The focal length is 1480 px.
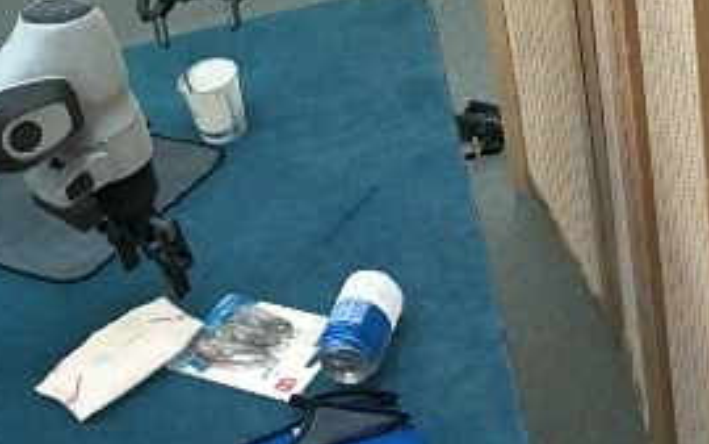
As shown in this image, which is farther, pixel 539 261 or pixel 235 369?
pixel 539 261

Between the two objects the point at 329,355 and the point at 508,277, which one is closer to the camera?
the point at 329,355

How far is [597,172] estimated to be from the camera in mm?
2261

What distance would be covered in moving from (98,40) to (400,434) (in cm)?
46.7

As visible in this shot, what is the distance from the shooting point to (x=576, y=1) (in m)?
2.089

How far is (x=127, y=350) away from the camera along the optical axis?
1.566 meters

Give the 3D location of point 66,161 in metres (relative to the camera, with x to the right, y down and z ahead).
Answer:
(-0.282, -0.059, 1.444)

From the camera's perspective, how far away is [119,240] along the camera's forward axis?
159.0cm

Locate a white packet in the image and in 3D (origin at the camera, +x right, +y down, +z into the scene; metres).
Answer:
[87, 382], at (-0.282, 0.169, 1.542)

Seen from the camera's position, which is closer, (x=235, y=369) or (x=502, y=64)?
(x=235, y=369)

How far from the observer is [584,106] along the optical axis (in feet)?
7.220

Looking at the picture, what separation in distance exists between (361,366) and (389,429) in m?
0.092

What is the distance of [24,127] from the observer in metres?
1.360

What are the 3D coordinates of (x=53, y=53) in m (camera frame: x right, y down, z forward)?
(-0.279, -0.156, 1.370)

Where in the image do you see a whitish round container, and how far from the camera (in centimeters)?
[224,98], 187.0 centimeters

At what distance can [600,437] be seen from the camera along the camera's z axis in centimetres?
232.3

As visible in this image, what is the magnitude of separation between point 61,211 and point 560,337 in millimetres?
1267

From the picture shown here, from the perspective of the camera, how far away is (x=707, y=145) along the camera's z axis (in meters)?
1.208

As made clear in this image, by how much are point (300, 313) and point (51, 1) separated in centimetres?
43.0
